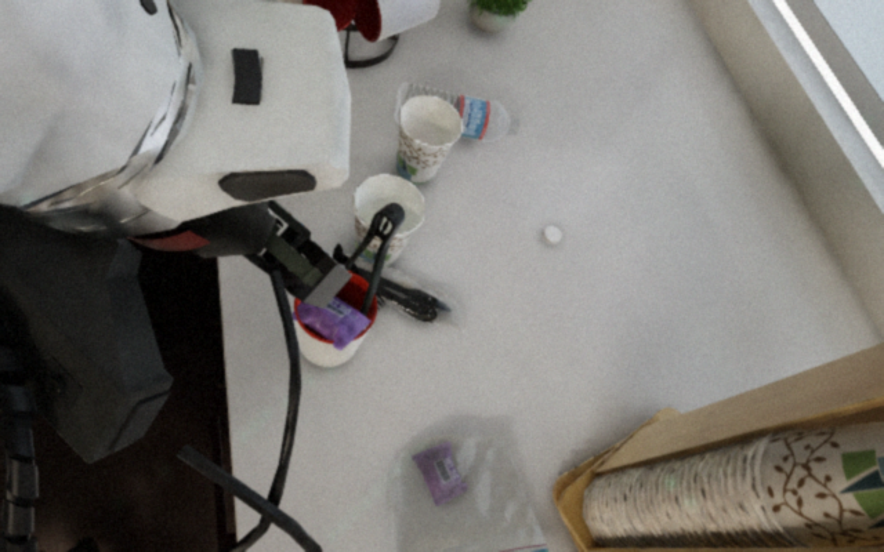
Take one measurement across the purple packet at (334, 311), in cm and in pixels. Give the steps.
Real span ≈ 4.2 cm
Opposite edges: (319, 332), (343, 301)
Apparent span = √((343 - 319)² + (332 - 301)²) = 39 px
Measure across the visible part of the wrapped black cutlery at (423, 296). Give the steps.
Real span ≈ 5.1 cm
Opposite edges: (413, 318), (429, 285)
Apparent span = √((429 - 413)² + (318 - 285)²) = 37 px
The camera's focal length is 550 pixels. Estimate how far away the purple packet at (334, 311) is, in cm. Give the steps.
Depth = focal length × real span / apparent span = 550 × 4.2 / 39 = 59.2 cm
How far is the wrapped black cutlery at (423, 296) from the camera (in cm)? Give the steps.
Depth = focal length × real span / apparent span = 550 × 5.1 / 37 = 75.8 cm
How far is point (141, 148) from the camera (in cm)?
16.2
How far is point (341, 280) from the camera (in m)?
0.316
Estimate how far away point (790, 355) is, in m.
0.848
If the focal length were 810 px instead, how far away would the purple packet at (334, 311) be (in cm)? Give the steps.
Depth = focal length × real span / apparent span = 810 × 4.2 / 39 = 87.2 cm
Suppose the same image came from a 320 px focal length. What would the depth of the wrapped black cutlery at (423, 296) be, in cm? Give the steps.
Depth = focal length × real span / apparent span = 320 × 5.1 / 37 = 44.1 cm
